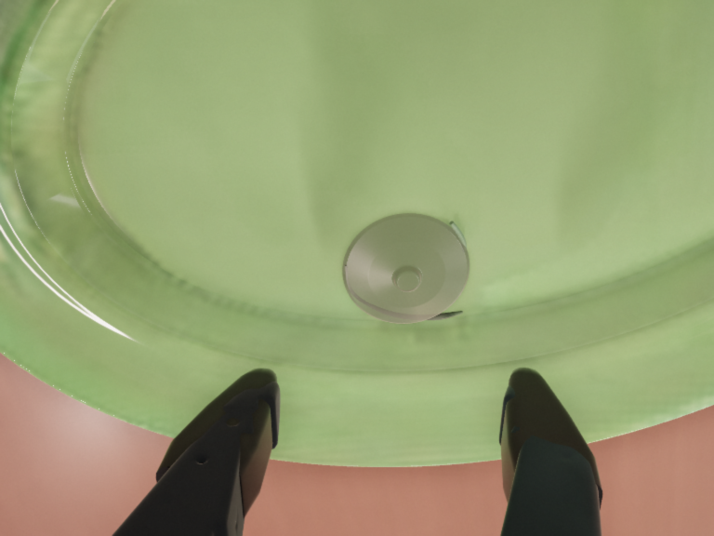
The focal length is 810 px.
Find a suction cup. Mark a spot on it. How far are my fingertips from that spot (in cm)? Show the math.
Where the fingertips would meet: pixel (353, 389), depth ≈ 15.0 cm
Suction cup: pixel (392, 252), depth ≈ 17.0 cm
Forward = object depth − fingertip depth = 17.0 − 15.0 = 2.0 cm
Right of the fingertips ≈ 0.8 cm
Down from the fingertips ≈ -2.6 cm
Distance = √(forward² + right² + down²) = √(2.0² + 0.8² + (-2.6)²) = 3.4 cm
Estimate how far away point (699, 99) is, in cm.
15.8
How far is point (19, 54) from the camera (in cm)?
14.2
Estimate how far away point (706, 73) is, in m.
0.16
